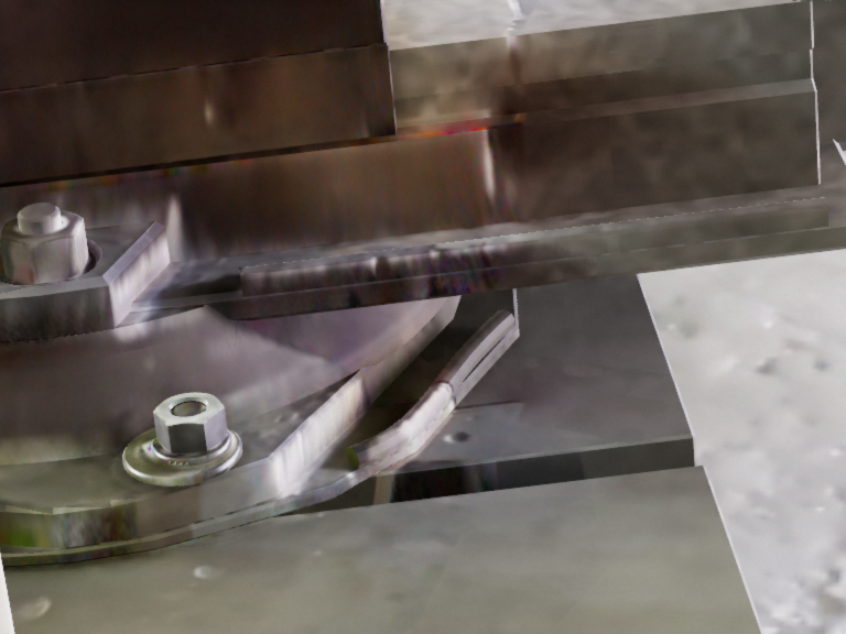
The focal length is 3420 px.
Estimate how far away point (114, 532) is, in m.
1.001
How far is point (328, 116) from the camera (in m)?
1.037
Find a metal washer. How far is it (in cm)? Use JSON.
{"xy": [140, 449], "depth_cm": 101.4}
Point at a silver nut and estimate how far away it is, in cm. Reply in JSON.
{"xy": [187, 428], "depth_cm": 99.8}
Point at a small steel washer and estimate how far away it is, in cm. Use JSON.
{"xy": [169, 458], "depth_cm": 100.2}
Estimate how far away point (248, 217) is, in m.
1.051
